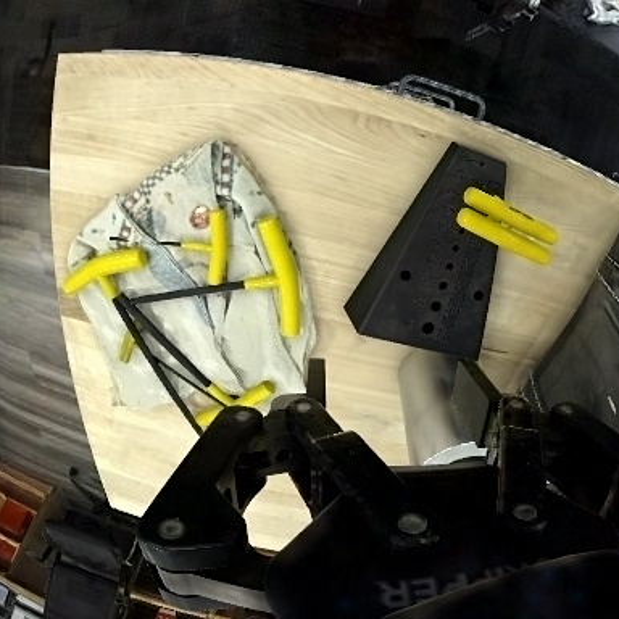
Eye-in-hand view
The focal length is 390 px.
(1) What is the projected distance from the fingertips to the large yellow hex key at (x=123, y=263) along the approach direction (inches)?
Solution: 8.3 inches.
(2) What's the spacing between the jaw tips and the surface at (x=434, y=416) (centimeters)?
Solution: 18.9 centimeters.
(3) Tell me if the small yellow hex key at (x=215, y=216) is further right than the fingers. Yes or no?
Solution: No.
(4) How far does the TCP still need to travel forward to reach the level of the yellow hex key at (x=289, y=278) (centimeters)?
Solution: 21.1 centimeters.
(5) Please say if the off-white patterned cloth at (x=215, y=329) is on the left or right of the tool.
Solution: Left.
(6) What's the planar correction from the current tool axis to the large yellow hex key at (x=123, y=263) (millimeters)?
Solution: Left 233 millimeters, then up 17 millimeters.
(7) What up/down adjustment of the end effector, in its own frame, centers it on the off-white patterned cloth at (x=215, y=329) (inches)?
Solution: Down 2.4 inches.
